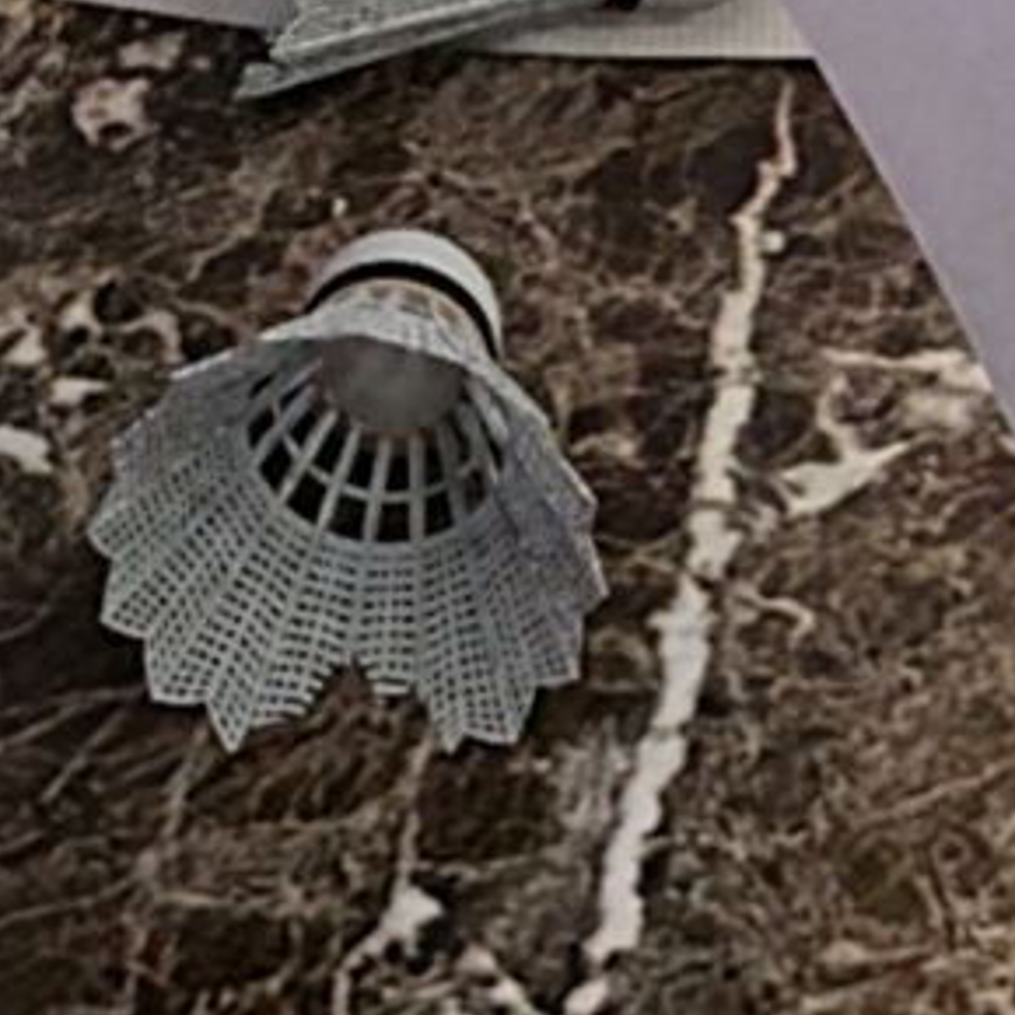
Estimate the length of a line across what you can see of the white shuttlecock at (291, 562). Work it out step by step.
Real size ≈ 5.9 cm
Edges: (143, 637), (552, 433)
Size in the image = √((552 − 143)² + (637 − 433)²) = 457 px
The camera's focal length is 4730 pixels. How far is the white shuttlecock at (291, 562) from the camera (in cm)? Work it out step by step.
Distance = focal length × real size / size in the image = 4730 × 5.9 / 457 = 61.1 cm
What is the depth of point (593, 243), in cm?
66.7
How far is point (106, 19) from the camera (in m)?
0.709
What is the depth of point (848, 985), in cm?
56.1
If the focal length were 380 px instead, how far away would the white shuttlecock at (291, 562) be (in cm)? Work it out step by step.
Distance = focal length × real size / size in the image = 380 × 5.9 / 457 = 4.9 cm
